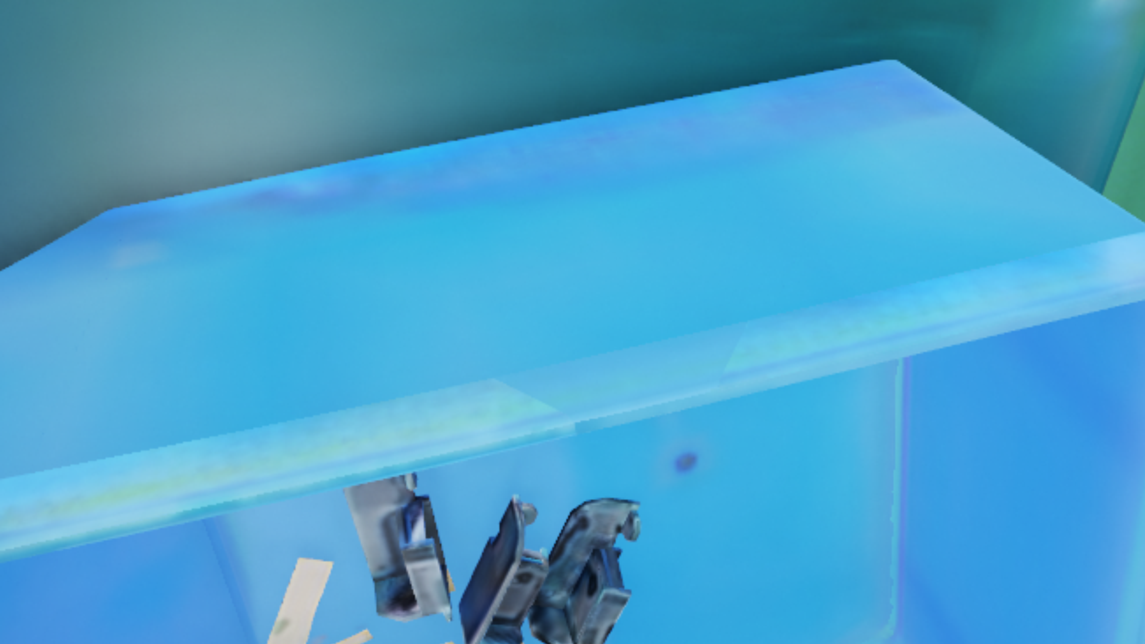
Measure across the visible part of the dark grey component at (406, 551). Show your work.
Physical span ≈ 1.0 cm
Edges: (367, 562), (441, 543)
Apparent span = √((441 − 367)² + (562 − 543)²) = 76 px
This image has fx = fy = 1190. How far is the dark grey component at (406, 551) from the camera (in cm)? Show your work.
Distance = focal length × physical span / apparent span = 1190 × 1.0 / 76 = 15.7 cm
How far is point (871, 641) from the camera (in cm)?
20.4
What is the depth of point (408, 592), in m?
0.164
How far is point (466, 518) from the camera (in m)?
0.170
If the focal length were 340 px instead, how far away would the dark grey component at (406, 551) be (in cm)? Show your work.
Distance = focal length × physical span / apparent span = 340 × 1.0 / 76 = 4.5 cm
